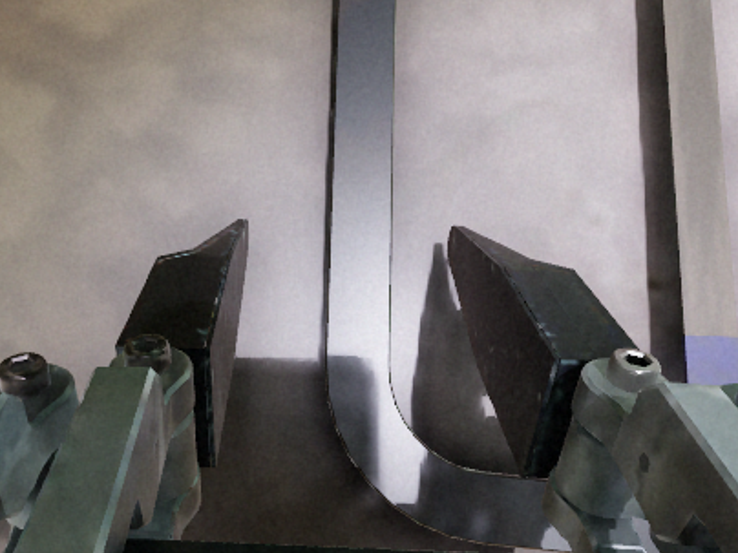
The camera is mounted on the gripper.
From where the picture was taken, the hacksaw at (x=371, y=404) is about five inches away.
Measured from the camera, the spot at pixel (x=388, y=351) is five inches away.
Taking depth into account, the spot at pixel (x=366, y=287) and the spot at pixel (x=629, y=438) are three inches apart.
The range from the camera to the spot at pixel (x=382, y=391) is five inches.
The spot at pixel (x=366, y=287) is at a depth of five inches.
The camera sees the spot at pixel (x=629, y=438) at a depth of three inches.
